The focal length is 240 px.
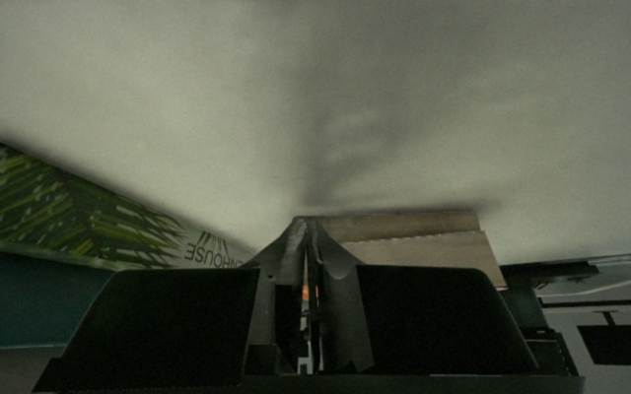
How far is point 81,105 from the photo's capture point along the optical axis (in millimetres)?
86

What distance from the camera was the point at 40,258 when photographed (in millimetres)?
118

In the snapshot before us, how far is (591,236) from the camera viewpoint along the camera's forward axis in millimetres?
230

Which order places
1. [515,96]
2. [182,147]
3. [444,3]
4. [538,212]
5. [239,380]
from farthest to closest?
[538,212] → [182,147] → [515,96] → [444,3] → [239,380]

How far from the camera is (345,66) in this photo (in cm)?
7.5

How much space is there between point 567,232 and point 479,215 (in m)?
0.114

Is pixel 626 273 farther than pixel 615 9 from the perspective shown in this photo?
Yes

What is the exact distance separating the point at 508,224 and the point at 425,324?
21.7 centimetres

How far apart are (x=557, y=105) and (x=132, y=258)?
213 mm

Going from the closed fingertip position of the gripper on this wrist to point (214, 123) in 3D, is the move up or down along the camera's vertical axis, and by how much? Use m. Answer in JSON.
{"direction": "up", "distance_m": 0.039}

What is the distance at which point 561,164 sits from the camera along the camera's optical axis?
0.405 feet

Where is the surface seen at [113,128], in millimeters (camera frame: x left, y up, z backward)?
(80, 27, -96)

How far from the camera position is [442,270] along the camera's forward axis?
0.118 ft

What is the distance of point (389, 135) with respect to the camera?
10.3 cm

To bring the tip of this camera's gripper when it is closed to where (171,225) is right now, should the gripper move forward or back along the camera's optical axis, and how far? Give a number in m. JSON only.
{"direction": "forward", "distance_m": 0.025}

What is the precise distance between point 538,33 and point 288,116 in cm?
7.8

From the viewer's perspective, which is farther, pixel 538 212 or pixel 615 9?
pixel 538 212

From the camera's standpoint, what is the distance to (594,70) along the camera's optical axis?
7.8 centimetres

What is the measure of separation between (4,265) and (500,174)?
9.48 inches

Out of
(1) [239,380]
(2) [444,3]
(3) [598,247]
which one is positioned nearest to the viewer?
(1) [239,380]

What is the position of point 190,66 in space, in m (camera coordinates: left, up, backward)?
(0.038, 0.040, -0.074)

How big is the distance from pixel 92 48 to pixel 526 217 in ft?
0.847

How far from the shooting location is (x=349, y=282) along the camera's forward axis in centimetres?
4.2

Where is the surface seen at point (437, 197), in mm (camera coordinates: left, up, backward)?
(-77, 0, -153)

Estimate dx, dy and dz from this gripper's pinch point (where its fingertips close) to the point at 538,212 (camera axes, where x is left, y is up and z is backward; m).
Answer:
(-0.165, -0.001, -0.034)

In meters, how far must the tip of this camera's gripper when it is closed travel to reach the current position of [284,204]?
0.024

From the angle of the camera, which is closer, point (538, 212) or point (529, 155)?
point (529, 155)
